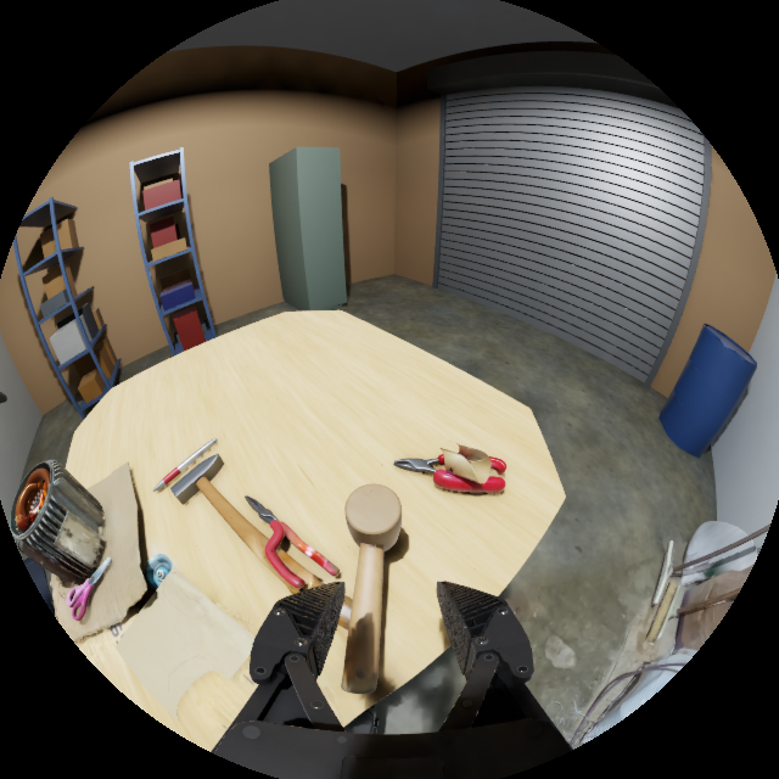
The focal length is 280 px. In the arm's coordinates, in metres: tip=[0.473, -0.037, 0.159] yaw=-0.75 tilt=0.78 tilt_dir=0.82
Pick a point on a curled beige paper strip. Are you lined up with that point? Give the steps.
Curled beige paper strip: at (477, 471)
Where the gripper would land if lowered vertically: (390, 608)
Error right in the image ~ 0.116 m
Error up in the image ~ 0.167 m
Image right, in the arm's axes = (cos(yaw), sin(yaw)) = (cos(-0.75), sin(-0.75)) = (0.732, -0.682)
Image up, in the arm's axes = (-sin(yaw), cos(yaw)) = (0.682, 0.732)
Move = error right * image right + error up * image up = 0.116 * (0.732, -0.682) + 0.167 * (0.682, 0.732) = (0.199, 0.043) m
Target = tip + move = (0.473, -0.037) + (0.199, 0.043) = (0.672, 0.006) m
Length of the move = sqrt(0.199**2 + 0.043**2) = 0.204 m
Lined up (within 0.02 m)? 0.204 >= 0.02, so no
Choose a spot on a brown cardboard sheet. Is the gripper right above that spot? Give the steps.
Brown cardboard sheet: at (125, 528)
Where the gripper would land if lowered vertically: (390, 608)
Error right in the image ~ -0.384 m
Error up in the image ~ 0.024 m
Image right, in the arm's axes = (cos(yaw), sin(yaw)) = (cos(-0.75), sin(-0.75)) = (0.732, -0.682)
Image up, in the arm's axes = (-sin(yaw), cos(yaw)) = (0.682, 0.732)
Move = error right * image right + error up * image up = -0.384 * (0.732, -0.682) + 0.024 * (0.682, 0.732) = (-0.265, 0.279) m
Target = tip + move = (0.473, -0.037) + (-0.265, 0.279) = (0.208, 0.242) m
Length of the move = sqrt((-0.265)**2 + 0.279**2) = 0.385 m
Lined up (within 0.02 m)? 0.385 >= 0.02, so no
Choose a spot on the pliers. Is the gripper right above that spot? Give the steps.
Pliers: at (279, 565)
Where the gripper would land if lowered vertically: (390, 608)
Error right in the image ~ -0.115 m
Error up in the image ~ 0.032 m
Image right, in the arm's axes = (cos(yaw), sin(yaw)) = (cos(-0.75), sin(-0.75)) = (0.732, -0.682)
Image up, in the arm's axes = (-sin(yaw), cos(yaw)) = (0.682, 0.732)
Move = error right * image right + error up * image up = -0.115 * (0.732, -0.682) + 0.032 * (0.682, 0.732) = (-0.062, 0.102) m
Target = tip + move = (0.473, -0.037) + (-0.062, 0.102) = (0.411, 0.065) m
Length of the move = sqrt((-0.062)**2 + 0.102**2) = 0.119 m
Lined up (within 0.02 m)? 0.119 >= 0.02, so no
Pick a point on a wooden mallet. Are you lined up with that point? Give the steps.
Wooden mallet: at (381, 513)
Where the gripper would land if lowered vertically: (390, 608)
Error right in the image ~ -0.008 m
Error up in the image ~ 0.080 m
Image right, in the arm's axes = (cos(yaw), sin(yaw)) = (cos(-0.75), sin(-0.75)) = (0.732, -0.682)
Image up, in the arm's axes = (-sin(yaw), cos(yaw)) = (0.682, 0.732)
Move = error right * image right + error up * image up = -0.008 * (0.732, -0.682) + 0.080 * (0.682, 0.732) = (0.049, 0.064) m
Target = tip + move = (0.473, -0.037) + (0.049, 0.064) = (0.522, 0.027) m
Length of the move = sqrt(0.049**2 + 0.064**2) = 0.081 m
Lined up (within 0.02 m)? 0.081 >= 0.02, so no
